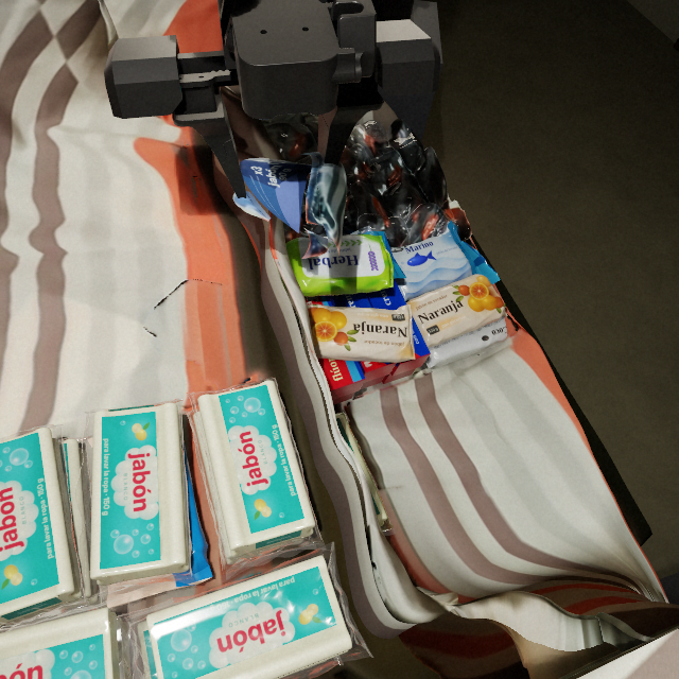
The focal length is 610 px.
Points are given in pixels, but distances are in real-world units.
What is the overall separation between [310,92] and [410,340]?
31.8 cm

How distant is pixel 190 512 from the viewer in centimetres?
41.8

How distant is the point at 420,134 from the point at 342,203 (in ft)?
1.71

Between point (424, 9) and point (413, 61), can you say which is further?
point (424, 9)

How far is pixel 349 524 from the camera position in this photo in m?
0.43

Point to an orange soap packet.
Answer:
[334, 324]

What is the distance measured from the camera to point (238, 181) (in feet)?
1.29

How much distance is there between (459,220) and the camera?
72.9 cm

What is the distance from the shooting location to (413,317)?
0.62 m

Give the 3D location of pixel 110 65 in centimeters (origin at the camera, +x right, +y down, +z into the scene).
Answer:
(-12.0, -14.5, 32.2)

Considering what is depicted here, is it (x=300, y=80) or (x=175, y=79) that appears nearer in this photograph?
(x=300, y=80)

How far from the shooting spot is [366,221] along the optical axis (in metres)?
0.66

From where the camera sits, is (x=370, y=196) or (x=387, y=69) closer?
(x=387, y=69)

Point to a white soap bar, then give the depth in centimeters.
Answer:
(118,538), 37.4 centimeters

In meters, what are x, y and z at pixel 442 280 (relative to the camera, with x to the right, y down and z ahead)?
(0.114, -0.065, 0.673)

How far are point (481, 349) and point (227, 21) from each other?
450 mm

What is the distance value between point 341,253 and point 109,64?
288 mm

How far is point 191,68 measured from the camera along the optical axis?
0.35 m

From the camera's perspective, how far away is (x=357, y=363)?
1.921 feet
